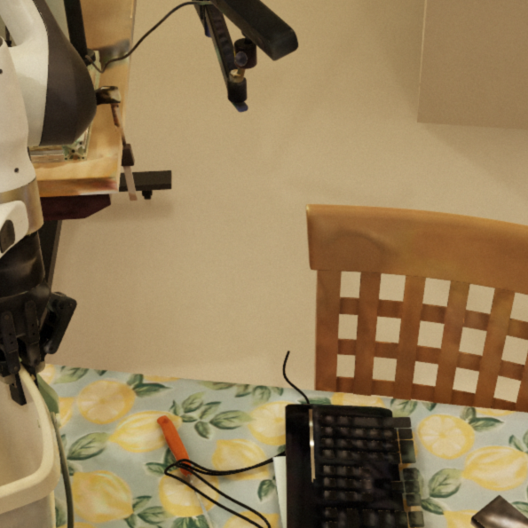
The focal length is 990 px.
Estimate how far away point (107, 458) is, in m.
1.23
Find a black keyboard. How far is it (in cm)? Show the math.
Pixel: (340, 517)
Edge pixels: (285, 485), (403, 485)
Size in pixels = 403 - 285 = 118 px
Real size: about 14.0 cm
Distance from the camera = focal length * real size / size in pixels = 990 * 14.0 / 118 = 117.5 cm
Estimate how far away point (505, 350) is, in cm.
246.5
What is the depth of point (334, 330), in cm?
136.6
